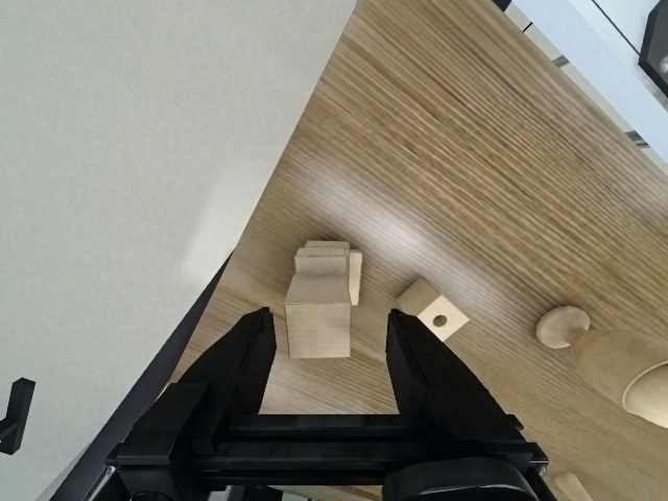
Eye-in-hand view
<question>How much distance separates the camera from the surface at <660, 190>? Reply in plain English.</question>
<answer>It's 14.2 cm away.</answer>
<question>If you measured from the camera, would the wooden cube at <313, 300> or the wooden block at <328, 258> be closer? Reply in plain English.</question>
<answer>The wooden cube.</answer>
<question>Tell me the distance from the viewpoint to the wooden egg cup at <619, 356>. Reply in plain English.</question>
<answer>That's 12.6 cm.</answer>
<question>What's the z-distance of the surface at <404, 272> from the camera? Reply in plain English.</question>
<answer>15.8 cm, roughly.</answer>
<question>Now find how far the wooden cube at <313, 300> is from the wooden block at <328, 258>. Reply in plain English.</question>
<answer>The distance is about 2.9 cm.</answer>
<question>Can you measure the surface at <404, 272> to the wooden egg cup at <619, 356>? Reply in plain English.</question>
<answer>Around 13.7 cm.</answer>
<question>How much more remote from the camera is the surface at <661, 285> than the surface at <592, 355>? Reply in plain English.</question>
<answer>About 3.0 cm.</answer>
